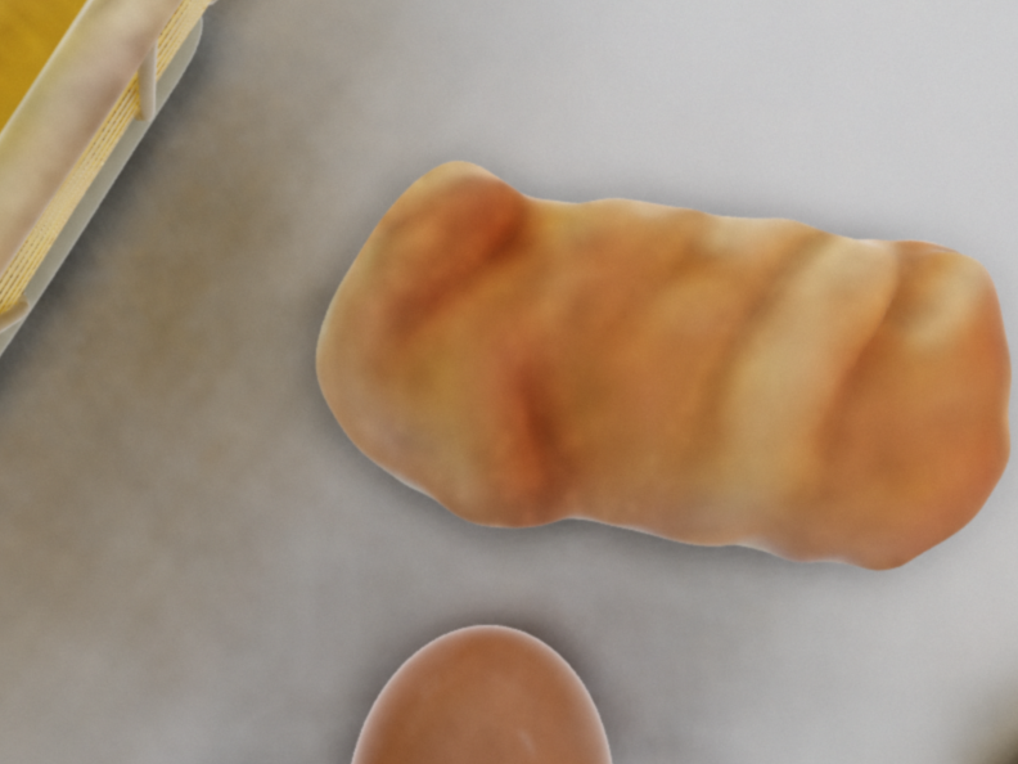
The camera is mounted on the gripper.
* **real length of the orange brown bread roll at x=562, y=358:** 108 mm.
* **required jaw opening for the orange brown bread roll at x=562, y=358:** 53 mm.
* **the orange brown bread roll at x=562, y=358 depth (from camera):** 132 mm.
